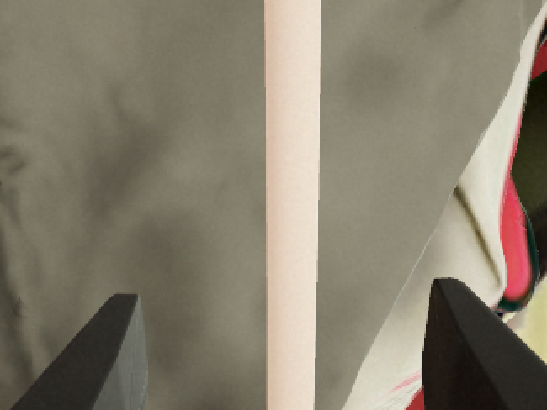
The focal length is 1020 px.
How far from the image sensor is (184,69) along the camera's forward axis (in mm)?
294

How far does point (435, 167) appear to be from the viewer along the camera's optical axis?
33.5 centimetres

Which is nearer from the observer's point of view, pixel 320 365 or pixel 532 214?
pixel 320 365

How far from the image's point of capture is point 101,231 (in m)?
0.309

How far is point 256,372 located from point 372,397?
6.9cm

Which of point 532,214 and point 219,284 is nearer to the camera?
point 219,284

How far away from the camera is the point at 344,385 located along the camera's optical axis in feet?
1.026

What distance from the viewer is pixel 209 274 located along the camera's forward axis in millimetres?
303

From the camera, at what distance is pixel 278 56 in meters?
0.153

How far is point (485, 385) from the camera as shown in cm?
8.5

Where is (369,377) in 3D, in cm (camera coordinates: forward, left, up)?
(35.4, -3.3, -6.0)

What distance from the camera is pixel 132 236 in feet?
1.013

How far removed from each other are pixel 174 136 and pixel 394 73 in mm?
79

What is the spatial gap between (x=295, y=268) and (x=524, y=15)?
23.3 centimetres

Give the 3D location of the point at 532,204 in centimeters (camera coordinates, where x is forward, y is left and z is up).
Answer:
(50.0, -12.7, 0.0)

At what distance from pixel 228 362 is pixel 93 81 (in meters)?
0.093

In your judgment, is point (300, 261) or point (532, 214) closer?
point (300, 261)
